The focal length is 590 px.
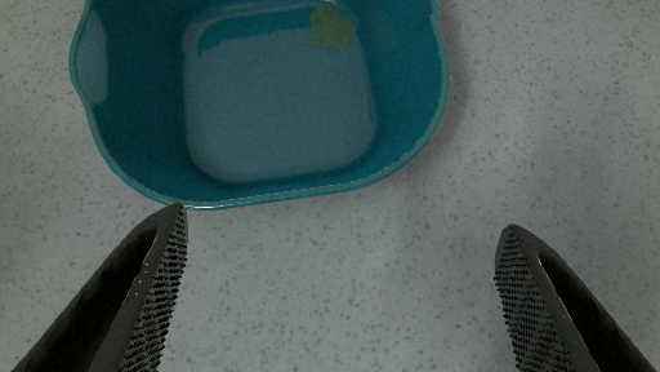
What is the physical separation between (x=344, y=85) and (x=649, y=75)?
222 millimetres

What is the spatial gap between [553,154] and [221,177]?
9.20 inches

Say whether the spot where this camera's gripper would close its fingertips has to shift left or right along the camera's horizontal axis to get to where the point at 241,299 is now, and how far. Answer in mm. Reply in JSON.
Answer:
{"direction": "left", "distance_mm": 62}

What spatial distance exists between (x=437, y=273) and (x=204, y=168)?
17.6 centimetres

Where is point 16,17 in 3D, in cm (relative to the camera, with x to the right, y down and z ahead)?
(-24.6, -13.2, 46.4)

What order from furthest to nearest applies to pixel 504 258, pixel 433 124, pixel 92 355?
pixel 433 124 → pixel 504 258 → pixel 92 355

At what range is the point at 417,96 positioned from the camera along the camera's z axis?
1.206 ft

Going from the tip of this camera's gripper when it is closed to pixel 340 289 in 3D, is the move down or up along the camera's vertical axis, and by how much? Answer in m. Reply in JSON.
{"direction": "down", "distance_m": 0.058}

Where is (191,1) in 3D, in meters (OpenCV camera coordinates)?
(-0.103, -0.137, 0.442)

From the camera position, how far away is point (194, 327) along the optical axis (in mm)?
387

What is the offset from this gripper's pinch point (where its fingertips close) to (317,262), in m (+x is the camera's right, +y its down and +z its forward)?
(-0.011, 0.041, 0.270)

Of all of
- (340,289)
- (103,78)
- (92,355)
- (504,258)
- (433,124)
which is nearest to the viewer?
(92,355)

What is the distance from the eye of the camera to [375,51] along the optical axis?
1.395ft

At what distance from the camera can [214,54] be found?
44.5cm

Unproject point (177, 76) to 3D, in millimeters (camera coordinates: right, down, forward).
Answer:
(-111, -79, 432)

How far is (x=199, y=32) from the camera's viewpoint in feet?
1.480

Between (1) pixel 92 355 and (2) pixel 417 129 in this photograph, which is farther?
(2) pixel 417 129

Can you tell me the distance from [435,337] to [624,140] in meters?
0.195

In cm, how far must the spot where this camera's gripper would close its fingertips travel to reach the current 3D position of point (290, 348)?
27.2

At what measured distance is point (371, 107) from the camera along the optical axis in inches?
16.76

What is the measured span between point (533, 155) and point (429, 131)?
0.414ft

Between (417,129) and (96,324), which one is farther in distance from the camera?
(417,129)

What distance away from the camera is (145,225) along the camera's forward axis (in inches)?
4.40

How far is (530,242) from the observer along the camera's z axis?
11.7 cm

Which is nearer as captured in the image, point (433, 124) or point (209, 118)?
point (433, 124)

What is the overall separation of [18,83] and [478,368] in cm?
38.7

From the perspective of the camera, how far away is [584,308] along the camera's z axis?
0.106m
